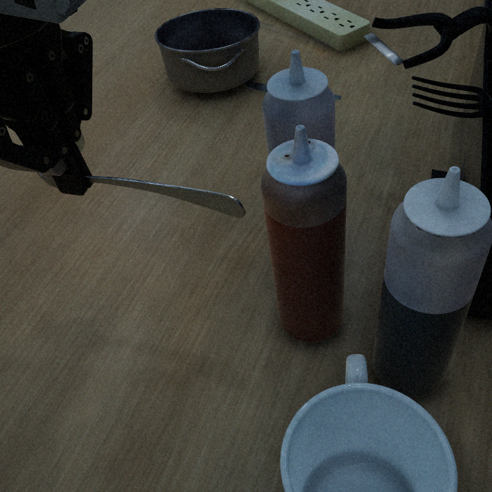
[request] Does the silver pot @ [196, 40] fit in 190 millimeters of space side to side? Reply YES or NO.
[reply] YES
[request] Need depth of the silver pot @ [196, 40] from the camera.
[reply] 663 millimeters
[request] The squeeze bottle @ [438, 296] is how far from the camera?
[reply] 258 millimeters
